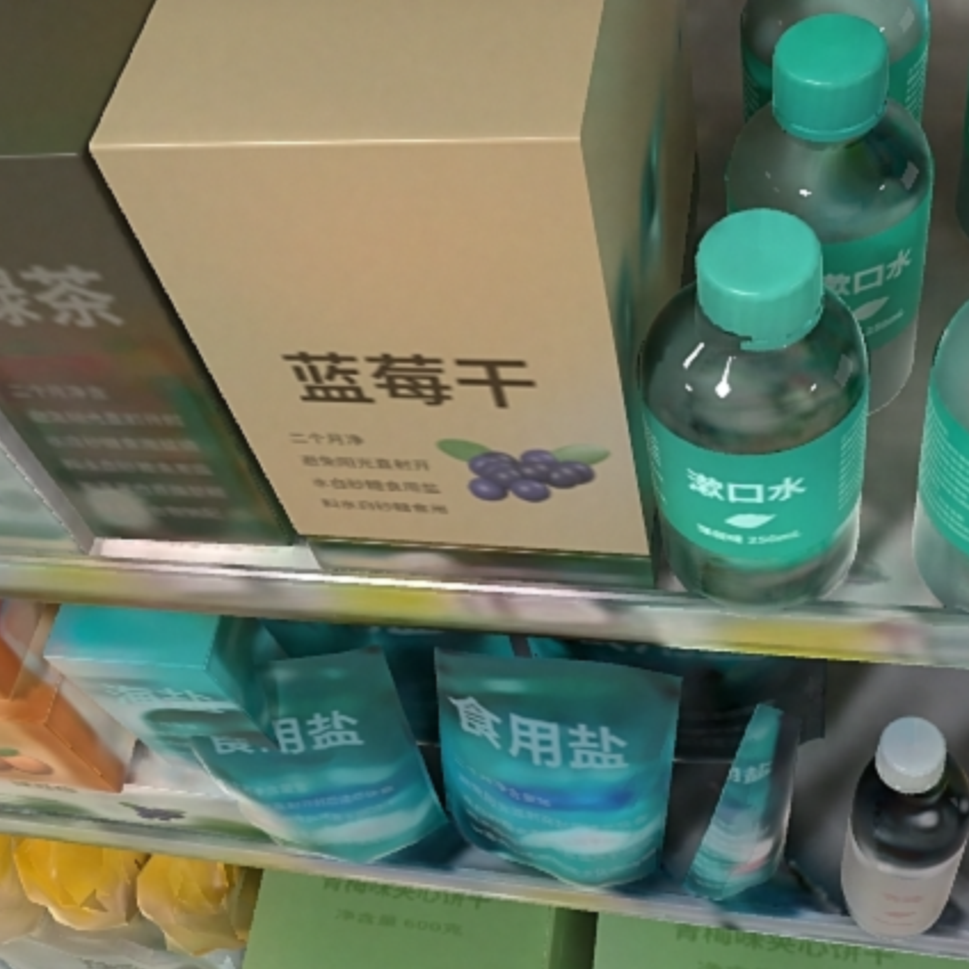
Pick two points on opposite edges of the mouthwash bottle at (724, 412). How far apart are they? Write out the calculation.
True size: about 6.4 cm
Endpoints: (642, 412), (867, 412)
Size in the image = 867 - 642 = 225 px
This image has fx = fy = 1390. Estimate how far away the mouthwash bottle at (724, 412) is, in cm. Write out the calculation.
Depth = focal length * true size / size in the image = 1390 * 6.4 / 225 = 39.5 cm
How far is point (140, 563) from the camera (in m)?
0.520
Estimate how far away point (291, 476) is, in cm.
46.1
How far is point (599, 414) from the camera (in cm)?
40.0
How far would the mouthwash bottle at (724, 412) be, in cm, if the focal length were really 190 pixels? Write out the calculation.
Depth = focal length * true size / size in the image = 190 * 6.4 / 225 = 5.4 cm
